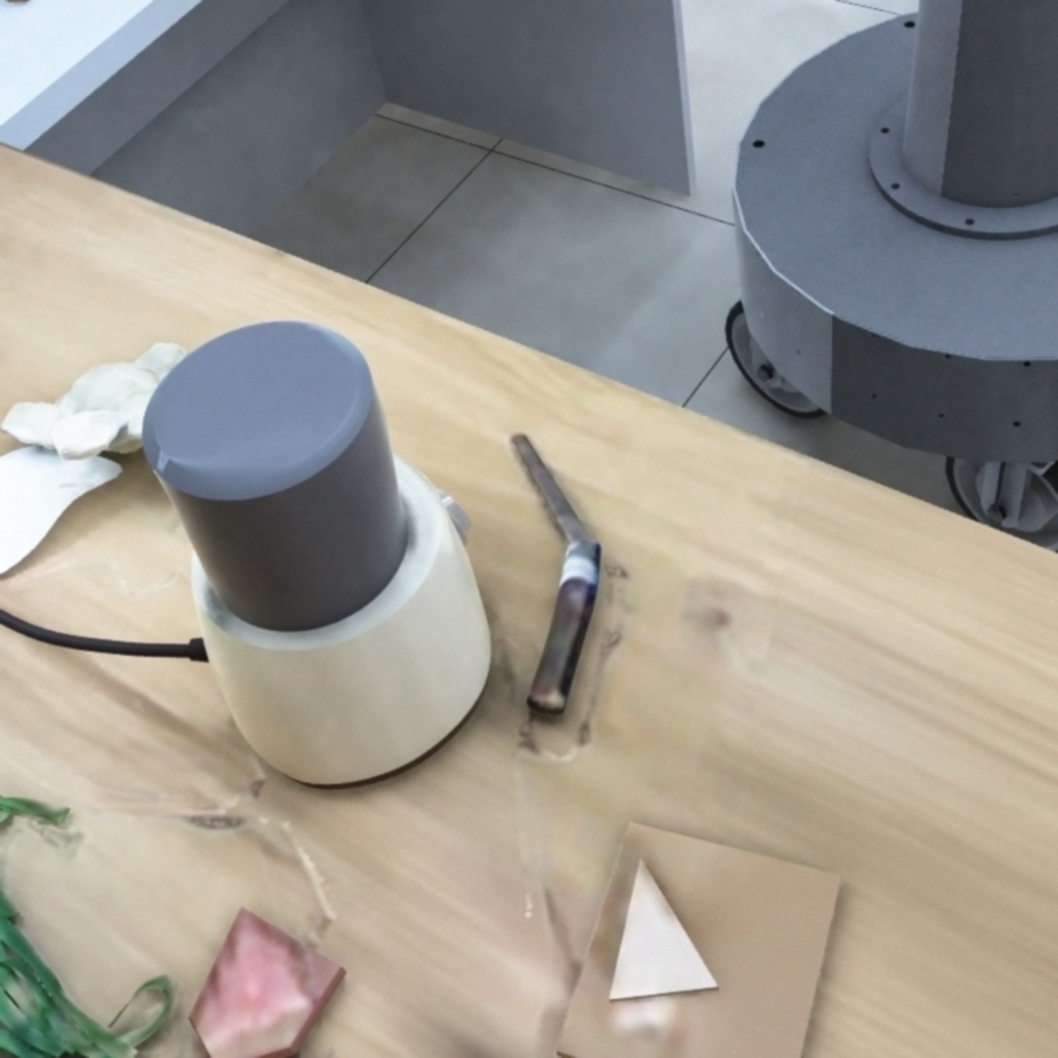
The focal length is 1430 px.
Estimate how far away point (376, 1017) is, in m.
0.56
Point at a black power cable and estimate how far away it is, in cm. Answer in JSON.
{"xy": [141, 652], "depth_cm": 62.6}
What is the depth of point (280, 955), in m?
0.57
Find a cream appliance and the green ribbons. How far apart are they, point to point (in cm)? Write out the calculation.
Cream appliance: pixel (335, 638), depth ≈ 57.1 cm
Green ribbons: pixel (29, 1031), depth ≈ 57.2 cm
Gap across the image ≈ 19.9 cm
Depth gap = 57.2 - 57.1 = 0.1 cm
Straight-line distance = √(gap across the image² + depth gap²) = √(19.9² + 0.1²) = 19.9 cm
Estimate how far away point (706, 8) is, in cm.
222.0
